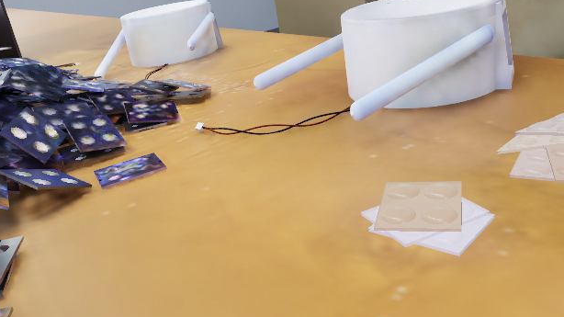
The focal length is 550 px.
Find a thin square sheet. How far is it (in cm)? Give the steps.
Position in the image: (404, 198)
Opposite edges: (379, 206), (462, 206)
Size in the image = 462 - 379 = 83 px
True size ~ 2.8 cm
Distance from the camera = focal length * true size / size in the image = 550 * 2.8 / 83 = 18.6 cm
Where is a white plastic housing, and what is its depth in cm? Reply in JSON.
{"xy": [416, 54], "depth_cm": 30.3}
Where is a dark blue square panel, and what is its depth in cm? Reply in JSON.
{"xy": [41, 177], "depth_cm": 27.2}
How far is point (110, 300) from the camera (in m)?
0.19
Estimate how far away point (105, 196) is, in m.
0.27
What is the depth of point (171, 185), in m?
0.27
